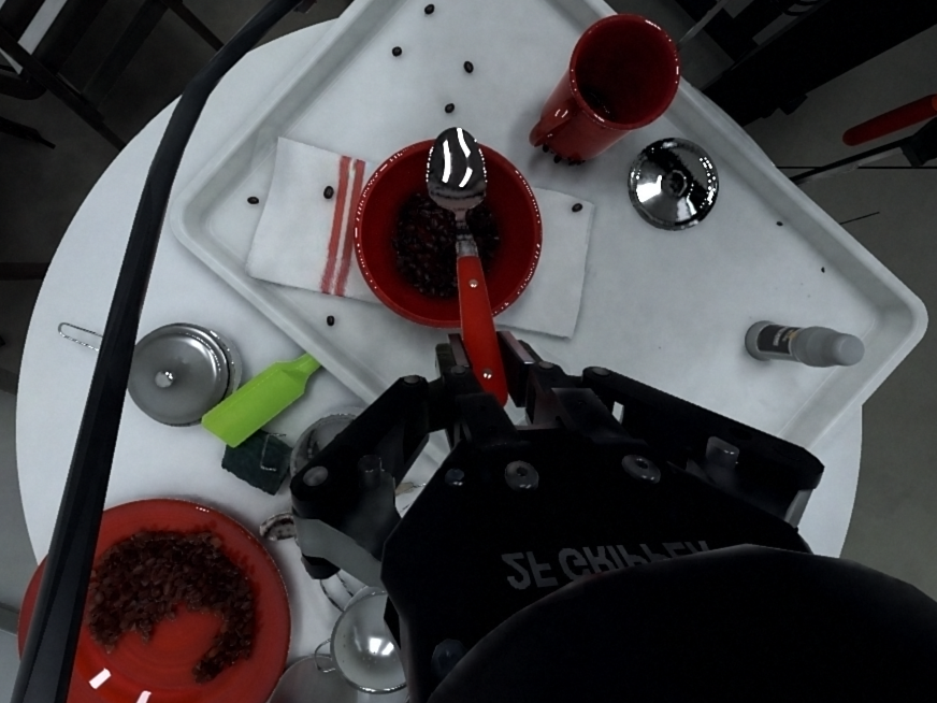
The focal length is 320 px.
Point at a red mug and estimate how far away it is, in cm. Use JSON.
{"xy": [648, 80], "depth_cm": 28.9}
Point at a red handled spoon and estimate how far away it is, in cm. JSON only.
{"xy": [463, 191], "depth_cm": 22.8}
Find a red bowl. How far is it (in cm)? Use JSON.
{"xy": [375, 207], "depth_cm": 29.6}
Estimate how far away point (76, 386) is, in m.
0.336
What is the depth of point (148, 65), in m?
1.035
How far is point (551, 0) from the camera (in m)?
0.336
